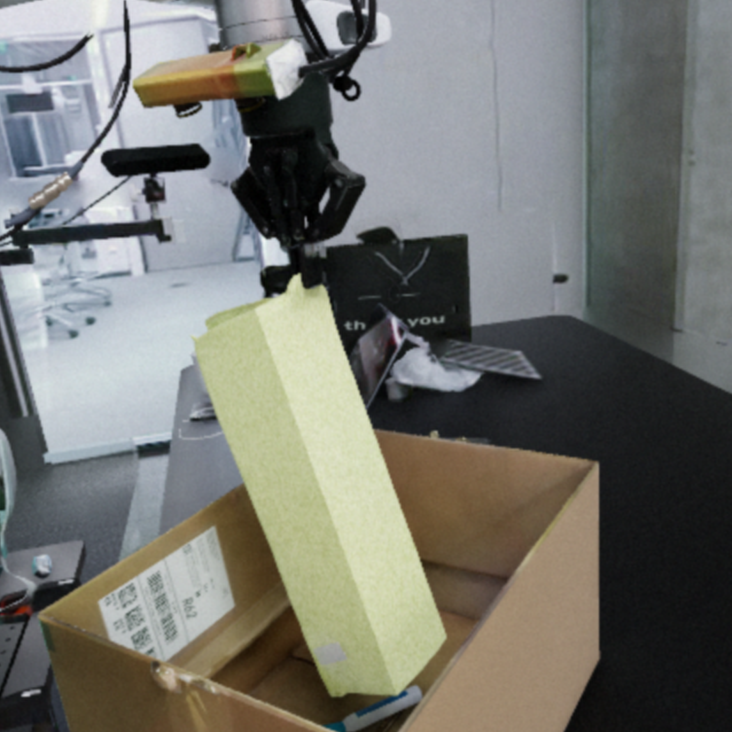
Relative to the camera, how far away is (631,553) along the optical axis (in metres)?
1.119

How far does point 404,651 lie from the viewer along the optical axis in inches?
27.19

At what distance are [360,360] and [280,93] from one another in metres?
1.431

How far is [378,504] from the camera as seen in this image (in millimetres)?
700

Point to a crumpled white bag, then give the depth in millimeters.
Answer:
[419, 360], 1840 millimeters

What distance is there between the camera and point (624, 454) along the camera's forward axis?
144.4 centimetres

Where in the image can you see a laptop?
(371, 373)

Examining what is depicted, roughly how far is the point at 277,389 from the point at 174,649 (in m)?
0.320

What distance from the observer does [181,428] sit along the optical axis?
5.889 feet

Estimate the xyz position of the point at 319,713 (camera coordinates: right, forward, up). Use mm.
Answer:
(-52, 856, -394)

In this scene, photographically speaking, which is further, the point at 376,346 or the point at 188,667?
the point at 376,346

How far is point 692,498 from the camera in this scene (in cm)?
125.9

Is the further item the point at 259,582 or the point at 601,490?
the point at 601,490

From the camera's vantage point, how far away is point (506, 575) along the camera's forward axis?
3.058ft

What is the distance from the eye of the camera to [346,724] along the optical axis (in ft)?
2.667

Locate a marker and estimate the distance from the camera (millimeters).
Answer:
[408,699], 841 millimeters

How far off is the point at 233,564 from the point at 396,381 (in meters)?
1.027

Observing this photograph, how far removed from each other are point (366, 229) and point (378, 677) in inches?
57.15

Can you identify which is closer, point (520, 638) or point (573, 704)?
point (520, 638)

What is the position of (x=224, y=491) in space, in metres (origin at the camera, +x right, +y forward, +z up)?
(-0.267, 1.447, -0.239)
